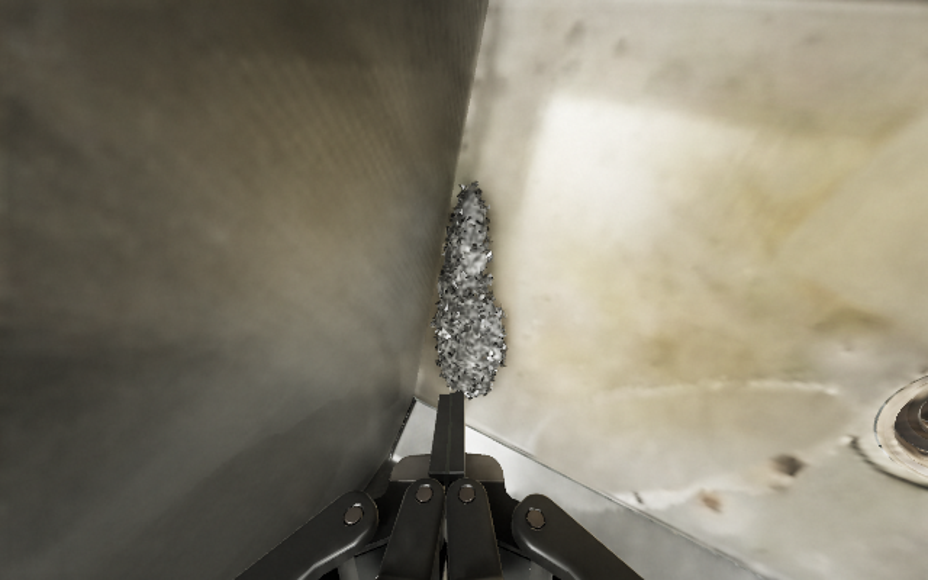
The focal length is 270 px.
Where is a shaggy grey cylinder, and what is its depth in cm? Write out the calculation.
Location: (469, 338)
Endpoints: (451, 213), (480, 394)
Size in the image = √((480 − 451)² + (394 − 213)²) = 183 px
Actual size ≈ 13.7 cm
Depth = focal length × actual size / size in the image = 270 × 13.7 / 183 = 20.2 cm
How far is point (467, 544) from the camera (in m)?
0.064
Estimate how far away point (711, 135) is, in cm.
13.1
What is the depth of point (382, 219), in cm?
12.6
